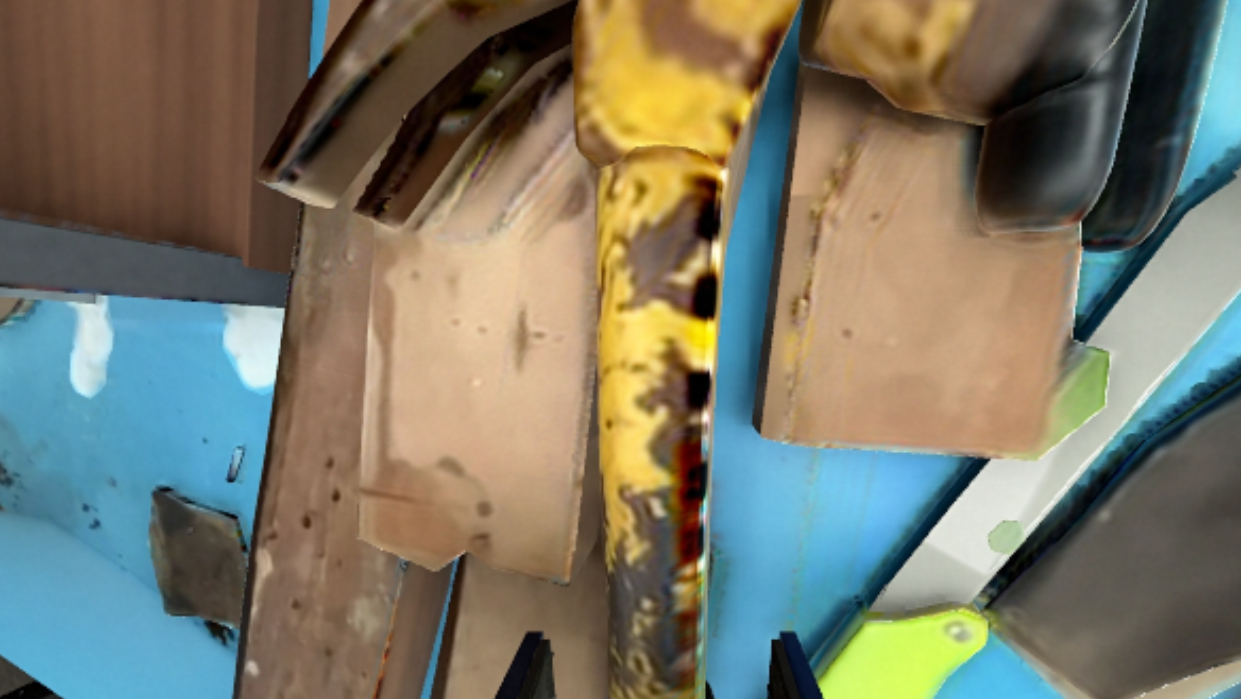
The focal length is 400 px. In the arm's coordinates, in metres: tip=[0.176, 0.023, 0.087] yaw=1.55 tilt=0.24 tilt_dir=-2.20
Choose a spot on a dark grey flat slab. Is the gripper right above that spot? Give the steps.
Dark grey flat slab: pixel (1212, 595)
Where the gripper would land: (674, 634)
Error right in the picture ≈ 0.131 m
Error up in the picture ≈ 0.019 m
Picture right, in the arm's axes = (cos(yaw), sin(yaw)) = (cos(1.55), sin(1.55)) = (0.021, 1.000)
Picture up, in the arm's axes = (-sin(yaw), cos(yaw)) = (-1.000, 0.021)
Move = error right × picture right + error up × picture up = 0.131 × (0.021, 1.000) + 0.019 × (-1.000, 0.021) = (-0.016, 0.131) m
Goal = tip + move = (0.176, 0.023) + (-0.016, 0.131) = (0.160, 0.154) m
Length of the move = √((-0.016)² + 0.131²) = 0.132 m
Lined up (within 0.02 m)? 0.132 ≥ 0.02, so no
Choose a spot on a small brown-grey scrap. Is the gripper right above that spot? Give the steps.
Small brown-grey scrap: pixel (177, 532)
Where the gripper would land: (674, 634)
Error right in the picture ≈ -0.231 m
Error up in the picture ≈ -0.002 m
Picture right, in the arm's axes = (cos(yaw), sin(yaw)) = (cos(1.55), sin(1.55)) = (0.021, 1.000)
Picture up, in the arm's axes = (-sin(yaw), cos(yaw)) = (-1.000, 0.021)
Move = error right × picture right + error up × picture up = -0.231 × (0.021, 1.000) + (-0.002) × (-1.000, 0.021) = (-0.003, -0.231) m
Goal = tip + move = (0.176, 0.023) + (-0.003, -0.231) = (0.173, -0.208) m
Length of the move = √((-0.003)² + (-0.231)²) = 0.231 m
Lined up (within 0.02 m)? 0.231 ≥ 0.02, so no
